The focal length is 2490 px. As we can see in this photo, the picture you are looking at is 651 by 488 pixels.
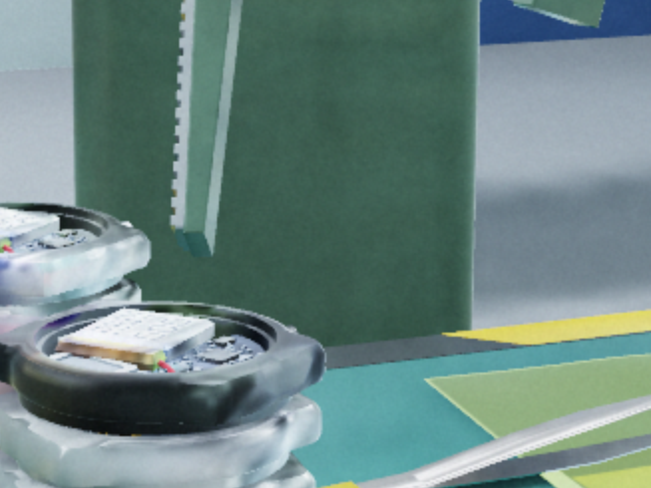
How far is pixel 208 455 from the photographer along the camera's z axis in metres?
0.370

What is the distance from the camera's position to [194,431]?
0.371m

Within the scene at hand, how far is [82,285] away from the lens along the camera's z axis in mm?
440

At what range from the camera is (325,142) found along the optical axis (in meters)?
0.888

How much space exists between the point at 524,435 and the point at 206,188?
0.309ft

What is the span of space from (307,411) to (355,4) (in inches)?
19.72

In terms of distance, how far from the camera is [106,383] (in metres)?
0.368

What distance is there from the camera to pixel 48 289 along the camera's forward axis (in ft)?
1.421

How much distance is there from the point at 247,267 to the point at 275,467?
51.7 centimetres

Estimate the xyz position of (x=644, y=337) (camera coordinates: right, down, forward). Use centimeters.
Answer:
(8.9, 2.6, 69.2)

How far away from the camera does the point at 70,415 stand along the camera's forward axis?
1.219ft

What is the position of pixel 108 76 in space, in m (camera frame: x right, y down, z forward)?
(-0.076, -0.059, 0.880)

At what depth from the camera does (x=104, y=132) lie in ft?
2.907

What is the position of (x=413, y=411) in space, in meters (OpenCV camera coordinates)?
(0.022, 0.042, 0.628)

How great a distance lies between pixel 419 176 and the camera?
0.891 m
